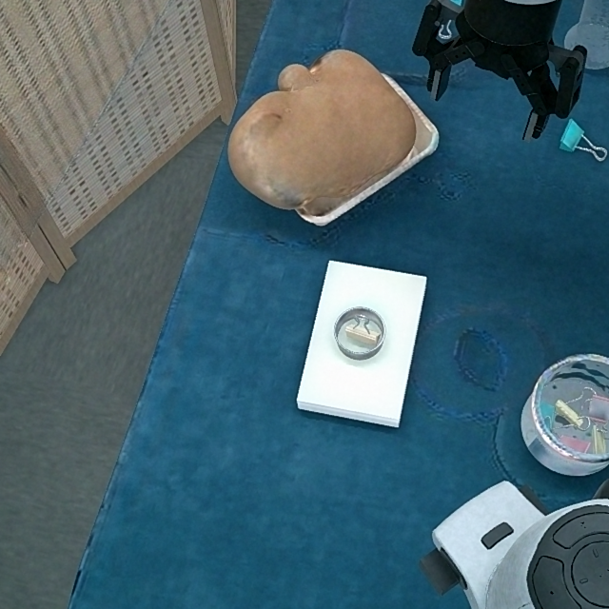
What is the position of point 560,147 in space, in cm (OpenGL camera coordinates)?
(28.0, 17.1, -112.9)

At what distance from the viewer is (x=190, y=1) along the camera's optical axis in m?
1.718

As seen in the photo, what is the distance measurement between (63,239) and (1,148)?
0.315 m

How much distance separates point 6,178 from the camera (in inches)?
64.50

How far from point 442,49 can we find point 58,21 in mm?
794

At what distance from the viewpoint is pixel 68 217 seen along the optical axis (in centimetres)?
185.2

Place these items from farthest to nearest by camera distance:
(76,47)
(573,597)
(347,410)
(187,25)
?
(187,25)
(76,47)
(347,410)
(573,597)

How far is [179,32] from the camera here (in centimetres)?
175.0

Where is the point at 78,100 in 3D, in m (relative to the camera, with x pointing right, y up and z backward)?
(-0.363, 0.328, -1.660)

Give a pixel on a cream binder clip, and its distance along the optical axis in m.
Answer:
[365, 335], 1.006 m

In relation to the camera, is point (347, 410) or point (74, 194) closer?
point (347, 410)

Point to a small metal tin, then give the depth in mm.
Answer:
(370, 315), 1023 mm

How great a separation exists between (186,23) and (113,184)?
330mm

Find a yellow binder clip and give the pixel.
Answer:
(563, 407)

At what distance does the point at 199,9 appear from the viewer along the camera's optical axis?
5.741 feet

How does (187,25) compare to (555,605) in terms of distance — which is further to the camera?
(187,25)

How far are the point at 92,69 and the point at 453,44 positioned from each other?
894mm

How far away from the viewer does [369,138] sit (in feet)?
3.424

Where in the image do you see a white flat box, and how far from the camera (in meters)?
(347, 393), 1.001 meters

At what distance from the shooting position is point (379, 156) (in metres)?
1.058

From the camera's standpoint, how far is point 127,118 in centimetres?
179.3
